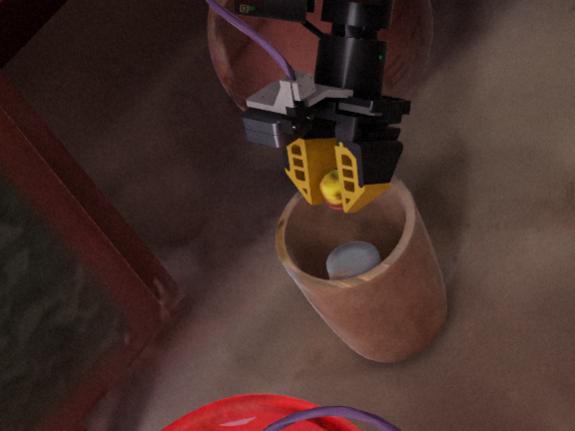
How far is it from point (94, 365) over to point (78, 269)? In millimeters, please. Return JSON. Answer: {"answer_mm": 108}
What distance separates point (94, 365) from the camera? In millimeters, please. Return JSON. Answer: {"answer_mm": 1152}
Along the camera's optical axis, how much farther is point (361, 299) than point (274, 426)? In millimeters, please. Return JSON. Answer: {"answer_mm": 328}
